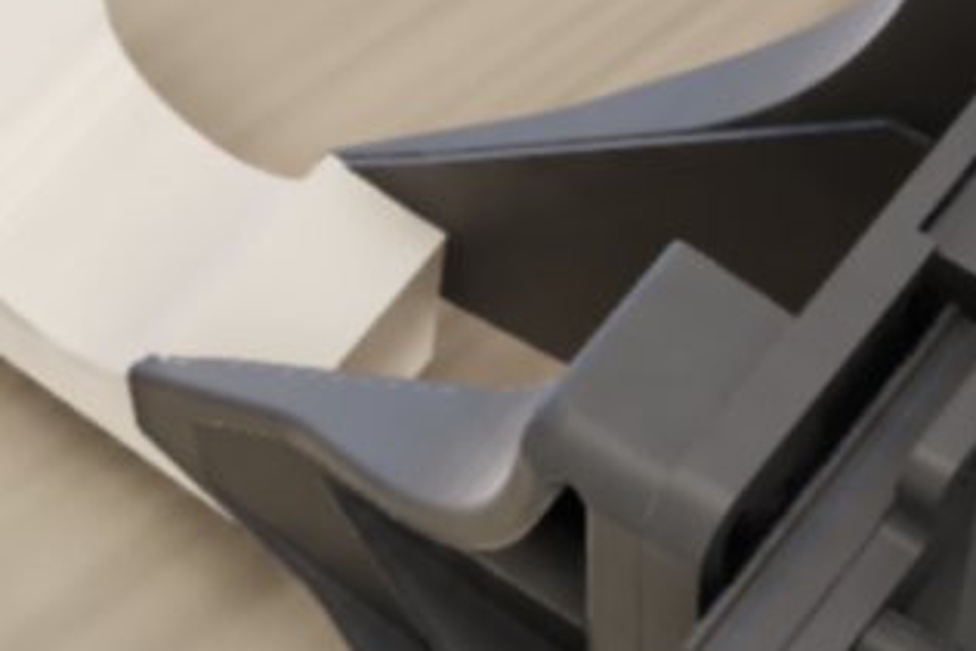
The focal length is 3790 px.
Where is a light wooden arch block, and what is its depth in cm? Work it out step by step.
Location: (78, 239)
Opposite edges: (22, 369), (193, 129)
Size in pixels = √((193 - 22)² + (369 - 129)²) = 295 px
True size ≈ 3.2 cm
Depth = focal length · true size / size in pixels = 3790 · 3.2 / 295 = 41.1 cm
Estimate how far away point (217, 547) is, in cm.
41.9
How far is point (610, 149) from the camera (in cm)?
35.9
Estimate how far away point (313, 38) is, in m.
0.449
